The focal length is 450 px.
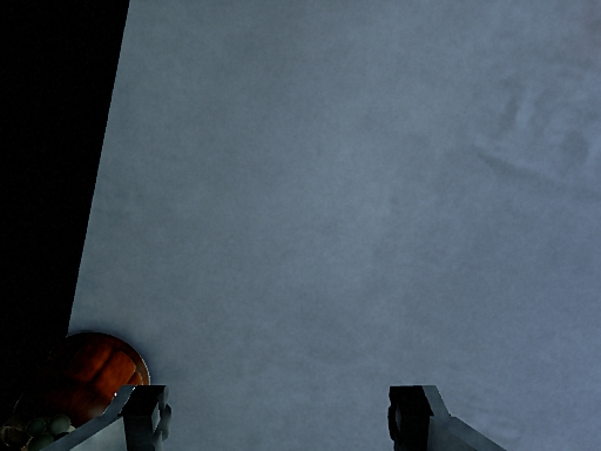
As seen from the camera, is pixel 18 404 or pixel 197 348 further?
pixel 197 348

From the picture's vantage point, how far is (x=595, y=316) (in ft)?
0.837

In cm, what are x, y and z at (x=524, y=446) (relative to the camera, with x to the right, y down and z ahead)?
(13.9, 13.8, 28.1)

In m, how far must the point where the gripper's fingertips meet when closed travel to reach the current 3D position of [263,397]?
0.129

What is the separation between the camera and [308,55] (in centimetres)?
21.6

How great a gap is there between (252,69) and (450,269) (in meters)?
0.147

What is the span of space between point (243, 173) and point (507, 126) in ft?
0.441

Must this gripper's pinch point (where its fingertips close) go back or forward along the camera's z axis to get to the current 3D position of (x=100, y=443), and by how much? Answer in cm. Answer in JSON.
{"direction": "back", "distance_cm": 2.7}

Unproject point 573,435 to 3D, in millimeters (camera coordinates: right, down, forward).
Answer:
(168, 129, 279)

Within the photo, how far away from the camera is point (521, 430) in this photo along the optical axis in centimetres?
27.8

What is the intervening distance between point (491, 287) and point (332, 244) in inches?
3.61

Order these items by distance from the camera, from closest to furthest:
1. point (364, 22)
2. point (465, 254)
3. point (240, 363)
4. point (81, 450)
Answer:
point (81, 450) < point (364, 22) < point (465, 254) < point (240, 363)

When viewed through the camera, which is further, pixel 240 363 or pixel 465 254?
pixel 240 363

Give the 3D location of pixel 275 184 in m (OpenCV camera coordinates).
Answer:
(-0.013, -0.021, 0.234)

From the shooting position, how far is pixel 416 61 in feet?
0.710

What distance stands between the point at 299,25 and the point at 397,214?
0.105 meters

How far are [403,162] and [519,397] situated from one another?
0.162 meters

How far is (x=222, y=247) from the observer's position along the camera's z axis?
0.244 m

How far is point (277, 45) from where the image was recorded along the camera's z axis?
215mm

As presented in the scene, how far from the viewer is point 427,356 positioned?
10.36 inches

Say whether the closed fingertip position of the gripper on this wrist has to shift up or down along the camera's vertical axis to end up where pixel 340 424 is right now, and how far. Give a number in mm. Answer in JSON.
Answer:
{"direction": "down", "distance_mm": 63}

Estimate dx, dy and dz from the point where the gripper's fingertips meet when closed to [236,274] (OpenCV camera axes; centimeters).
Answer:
(-2.8, -3.2, 9.7)

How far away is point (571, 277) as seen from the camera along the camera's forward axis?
248mm

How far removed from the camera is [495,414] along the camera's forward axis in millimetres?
274

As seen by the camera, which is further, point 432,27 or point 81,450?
point 432,27

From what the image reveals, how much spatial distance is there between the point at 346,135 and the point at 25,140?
2.859 ft

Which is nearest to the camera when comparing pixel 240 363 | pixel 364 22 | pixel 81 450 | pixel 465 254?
pixel 81 450
